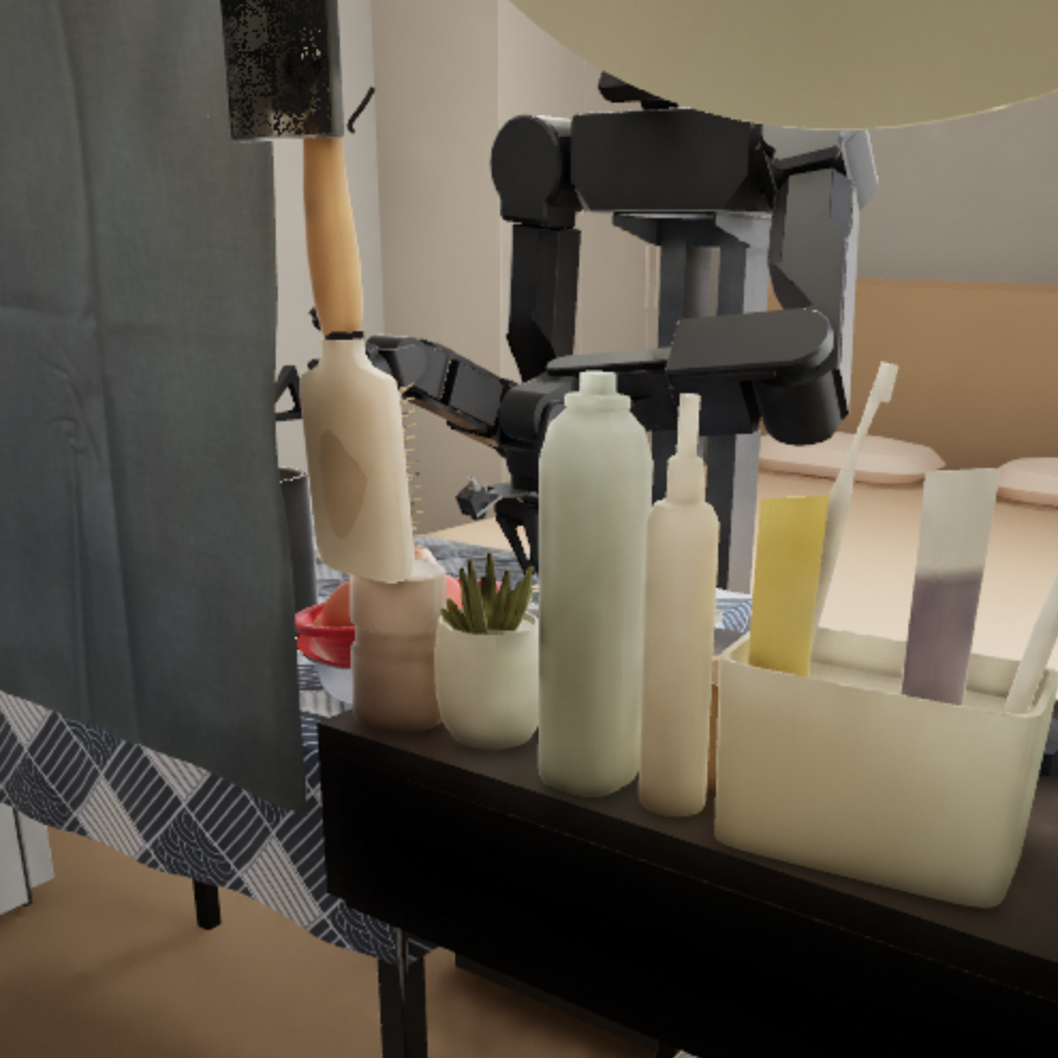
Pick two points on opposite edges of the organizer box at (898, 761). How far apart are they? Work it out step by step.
Physical span ≈ 15.6 cm
Edges: (718, 722), (1034, 792)
Span in pixels = √((1034 - 718)² + (792 - 722)²) = 324 px
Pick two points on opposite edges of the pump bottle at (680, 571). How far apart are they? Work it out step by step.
Physical span ≈ 22.9 cm
Edges: (672, 816), (687, 393)
Span in pixels = √((687 - 672)² + (816 - 393)²) = 423 px
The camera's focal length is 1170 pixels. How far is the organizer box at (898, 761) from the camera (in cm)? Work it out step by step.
Distance from the camera = focal length · physical span / span in pixels = 1170 · 15.6 / 324 = 56.3 cm
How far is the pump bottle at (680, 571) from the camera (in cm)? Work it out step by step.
Distance from the camera = focal length · physical span / span in pixels = 1170 · 22.9 / 423 = 63.3 cm
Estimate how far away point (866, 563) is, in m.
2.754
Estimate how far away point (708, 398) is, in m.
1.204
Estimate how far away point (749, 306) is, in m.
1.596
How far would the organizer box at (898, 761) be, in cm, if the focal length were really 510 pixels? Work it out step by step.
Distance from the camera = focal length · physical span / span in pixels = 510 · 15.6 / 324 = 24.6 cm
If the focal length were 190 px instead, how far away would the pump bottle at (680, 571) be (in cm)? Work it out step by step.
Distance from the camera = focal length · physical span / span in pixels = 190 · 22.9 / 423 = 10.3 cm
